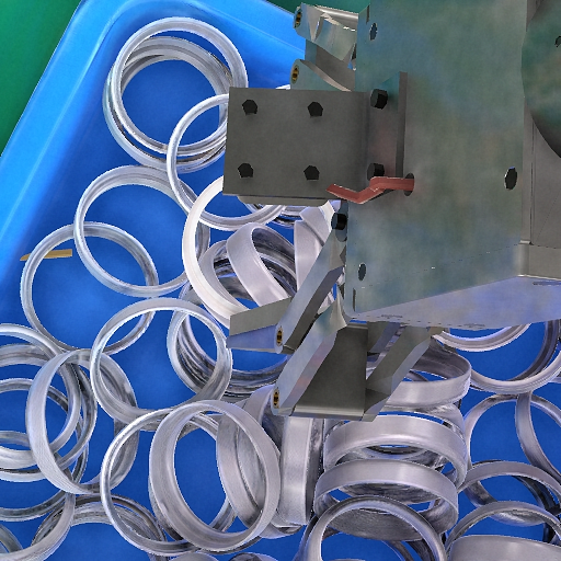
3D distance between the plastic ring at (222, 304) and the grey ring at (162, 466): 93 millimetres
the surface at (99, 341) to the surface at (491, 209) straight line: 264 millimetres
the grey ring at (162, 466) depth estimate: 455 millimetres
